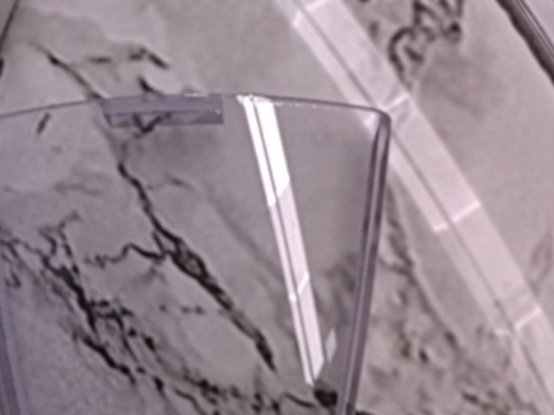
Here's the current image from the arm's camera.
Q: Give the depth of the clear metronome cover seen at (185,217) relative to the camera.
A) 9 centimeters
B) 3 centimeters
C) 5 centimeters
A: A) 9 centimeters
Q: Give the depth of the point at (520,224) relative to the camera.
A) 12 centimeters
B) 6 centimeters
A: A) 12 centimeters
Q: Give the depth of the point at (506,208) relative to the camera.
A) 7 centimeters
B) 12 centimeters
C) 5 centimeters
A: B) 12 centimeters
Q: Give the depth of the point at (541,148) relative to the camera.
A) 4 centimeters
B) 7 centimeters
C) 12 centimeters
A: C) 12 centimeters
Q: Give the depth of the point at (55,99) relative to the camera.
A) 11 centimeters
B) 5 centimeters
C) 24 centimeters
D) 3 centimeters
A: A) 11 centimeters
